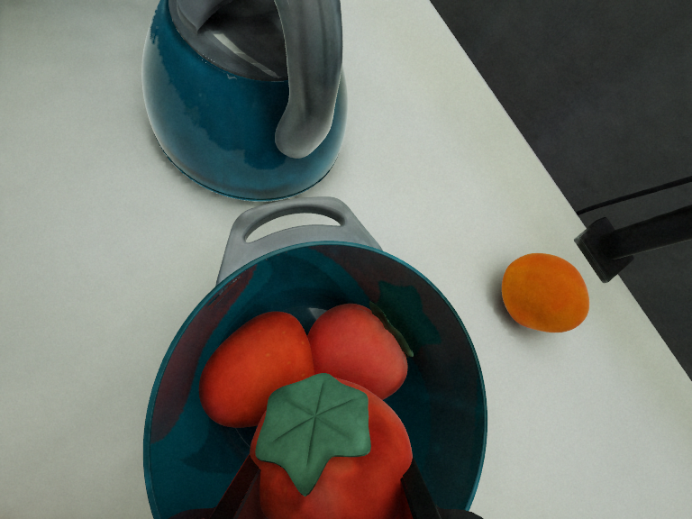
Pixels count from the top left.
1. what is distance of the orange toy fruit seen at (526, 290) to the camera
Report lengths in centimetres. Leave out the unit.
19.7
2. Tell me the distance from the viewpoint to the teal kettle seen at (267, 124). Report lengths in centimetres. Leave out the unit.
14.8
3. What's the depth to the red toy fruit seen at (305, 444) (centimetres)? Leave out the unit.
8.5
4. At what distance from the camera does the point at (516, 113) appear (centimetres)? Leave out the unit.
70.7
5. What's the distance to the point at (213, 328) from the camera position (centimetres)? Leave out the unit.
12.5
